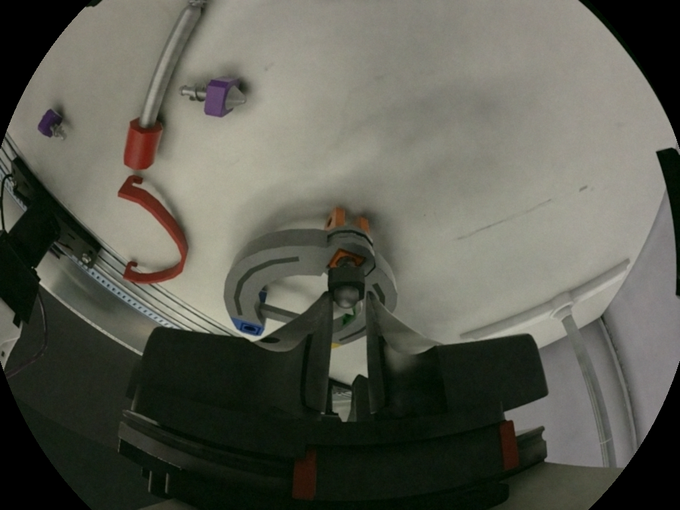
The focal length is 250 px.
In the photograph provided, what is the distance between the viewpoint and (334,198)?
0.563ft

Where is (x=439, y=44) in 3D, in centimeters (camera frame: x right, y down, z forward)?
(5.4, -11.5, 9.2)

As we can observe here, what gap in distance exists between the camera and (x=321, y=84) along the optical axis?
11.3 centimetres

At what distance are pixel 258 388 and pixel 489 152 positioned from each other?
18.2 cm

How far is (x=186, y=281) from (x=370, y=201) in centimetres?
22.7

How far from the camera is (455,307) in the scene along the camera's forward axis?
0.284m

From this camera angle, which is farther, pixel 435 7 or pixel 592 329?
pixel 592 329

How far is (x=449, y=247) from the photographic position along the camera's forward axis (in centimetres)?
20.6

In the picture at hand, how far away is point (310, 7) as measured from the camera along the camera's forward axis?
3.13 inches

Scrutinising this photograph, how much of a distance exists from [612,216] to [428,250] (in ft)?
0.861

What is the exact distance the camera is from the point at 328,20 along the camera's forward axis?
86 mm

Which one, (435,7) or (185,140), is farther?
(185,140)

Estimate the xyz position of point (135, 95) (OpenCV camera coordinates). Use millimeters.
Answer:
(-139, -109, 100)

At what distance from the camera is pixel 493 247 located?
205 mm

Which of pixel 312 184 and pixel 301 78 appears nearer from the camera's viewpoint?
pixel 301 78

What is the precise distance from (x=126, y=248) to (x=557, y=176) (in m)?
0.438

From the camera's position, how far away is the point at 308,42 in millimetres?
95
